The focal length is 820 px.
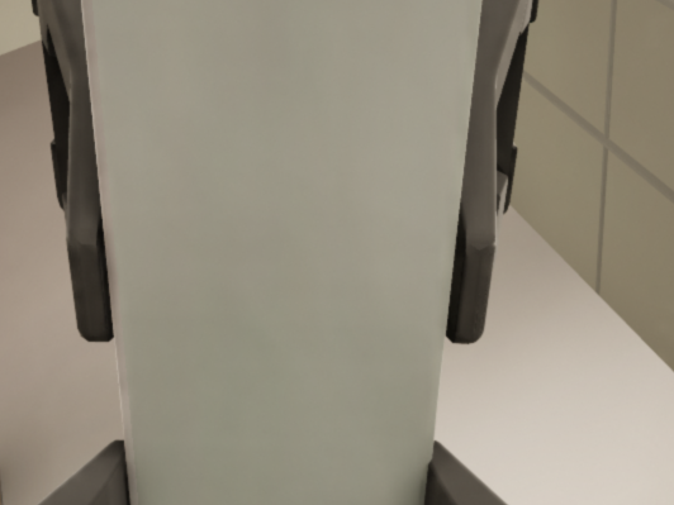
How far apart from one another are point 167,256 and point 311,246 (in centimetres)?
1.6

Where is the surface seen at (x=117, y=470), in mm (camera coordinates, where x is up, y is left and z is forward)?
(-27, 27, 99)

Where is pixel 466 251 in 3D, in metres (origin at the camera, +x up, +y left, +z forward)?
(0.000, -0.014, 0.091)

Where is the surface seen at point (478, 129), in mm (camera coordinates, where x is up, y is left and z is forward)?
(15, -18, 103)

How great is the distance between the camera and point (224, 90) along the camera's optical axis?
82mm

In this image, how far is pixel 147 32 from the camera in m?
0.079

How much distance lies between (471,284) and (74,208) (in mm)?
46

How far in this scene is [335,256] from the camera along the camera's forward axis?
0.090m

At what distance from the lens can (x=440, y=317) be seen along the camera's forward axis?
0.310 feet

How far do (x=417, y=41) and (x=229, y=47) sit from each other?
0.018m

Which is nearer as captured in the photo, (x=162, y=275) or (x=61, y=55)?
(x=162, y=275)

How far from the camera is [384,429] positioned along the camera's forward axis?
0.101m

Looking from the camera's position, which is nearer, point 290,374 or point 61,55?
point 290,374

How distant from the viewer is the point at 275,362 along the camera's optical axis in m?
0.096

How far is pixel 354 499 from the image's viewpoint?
10.6cm

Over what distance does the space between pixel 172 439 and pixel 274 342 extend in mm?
19

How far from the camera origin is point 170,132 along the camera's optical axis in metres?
0.083

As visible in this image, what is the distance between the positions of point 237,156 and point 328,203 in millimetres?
11

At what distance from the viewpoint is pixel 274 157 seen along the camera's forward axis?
8.5 cm
